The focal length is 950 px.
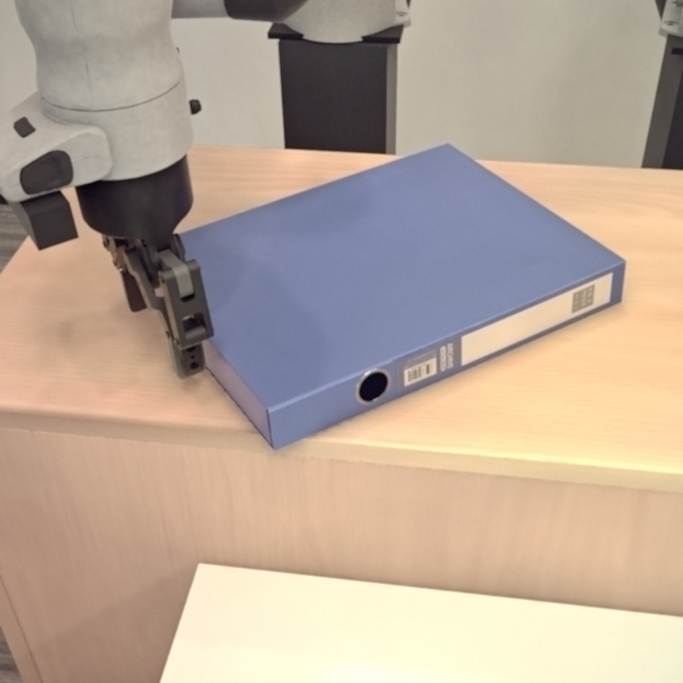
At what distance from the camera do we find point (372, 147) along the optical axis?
1.285 metres

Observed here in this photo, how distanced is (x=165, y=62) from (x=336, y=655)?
0.423 m

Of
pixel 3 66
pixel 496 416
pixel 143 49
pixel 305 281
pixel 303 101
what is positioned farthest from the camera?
pixel 3 66

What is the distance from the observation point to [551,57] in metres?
2.150

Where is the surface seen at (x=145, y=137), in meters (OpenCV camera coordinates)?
(-0.116, -0.121, 0.565)

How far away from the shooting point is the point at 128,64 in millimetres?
539

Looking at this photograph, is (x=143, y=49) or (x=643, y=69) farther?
(x=643, y=69)

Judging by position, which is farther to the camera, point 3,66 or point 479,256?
point 3,66

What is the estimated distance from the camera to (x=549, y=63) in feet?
7.086

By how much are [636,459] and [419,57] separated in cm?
172.6

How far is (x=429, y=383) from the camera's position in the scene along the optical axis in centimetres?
69.2

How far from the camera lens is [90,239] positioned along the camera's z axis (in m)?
0.857

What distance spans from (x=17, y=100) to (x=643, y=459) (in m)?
2.178

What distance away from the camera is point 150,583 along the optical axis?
79.0 cm

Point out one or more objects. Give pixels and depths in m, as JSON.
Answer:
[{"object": "blue folder", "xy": [380, 282], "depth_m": 0.729}]

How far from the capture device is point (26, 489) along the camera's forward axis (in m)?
0.736

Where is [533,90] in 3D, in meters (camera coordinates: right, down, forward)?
(0.443, -0.580, 2.206)

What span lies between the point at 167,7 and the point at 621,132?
1.879m
